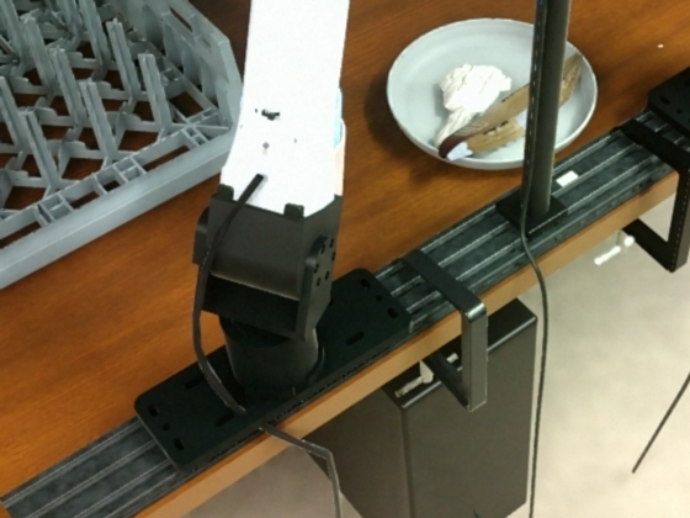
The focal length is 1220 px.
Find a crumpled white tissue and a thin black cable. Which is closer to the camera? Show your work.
Crumpled white tissue: pixel (483, 88), depth ≈ 107.2 cm
Thin black cable: pixel (525, 206), depth ≈ 95.0 cm
Comparison: 95.0 < 107.2
Closer: thin black cable
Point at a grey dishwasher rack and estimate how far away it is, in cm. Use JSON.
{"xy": [208, 53], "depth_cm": 102.6}
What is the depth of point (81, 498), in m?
0.824
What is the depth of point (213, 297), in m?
0.824
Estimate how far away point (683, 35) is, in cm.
115.6
